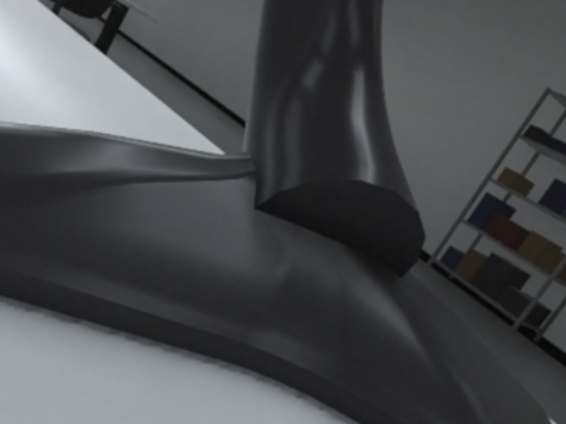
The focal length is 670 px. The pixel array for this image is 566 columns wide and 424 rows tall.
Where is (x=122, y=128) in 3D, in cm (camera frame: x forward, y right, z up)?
(27.6, -6.6, 3.5)

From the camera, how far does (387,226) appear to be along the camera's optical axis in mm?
143

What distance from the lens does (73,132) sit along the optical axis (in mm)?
129

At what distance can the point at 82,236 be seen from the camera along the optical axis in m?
0.106

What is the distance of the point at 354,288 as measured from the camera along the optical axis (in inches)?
5.48

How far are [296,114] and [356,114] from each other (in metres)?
0.013

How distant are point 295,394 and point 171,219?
41 mm

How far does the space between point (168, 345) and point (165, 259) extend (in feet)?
0.050

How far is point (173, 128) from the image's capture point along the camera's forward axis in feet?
1.156

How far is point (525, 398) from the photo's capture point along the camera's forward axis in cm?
17.4

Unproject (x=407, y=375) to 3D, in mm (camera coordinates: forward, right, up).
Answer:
(133, 25, -33)

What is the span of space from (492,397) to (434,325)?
2.1cm

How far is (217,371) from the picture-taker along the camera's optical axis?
4.61 inches

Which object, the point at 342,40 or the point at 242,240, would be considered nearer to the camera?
the point at 242,240

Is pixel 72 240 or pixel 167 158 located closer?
pixel 72 240

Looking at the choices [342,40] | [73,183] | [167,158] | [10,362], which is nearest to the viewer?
[10,362]

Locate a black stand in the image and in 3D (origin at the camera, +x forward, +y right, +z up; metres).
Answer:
(306, 236), at (0.141, 0.005, -0.005)

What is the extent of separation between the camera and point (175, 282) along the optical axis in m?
0.114
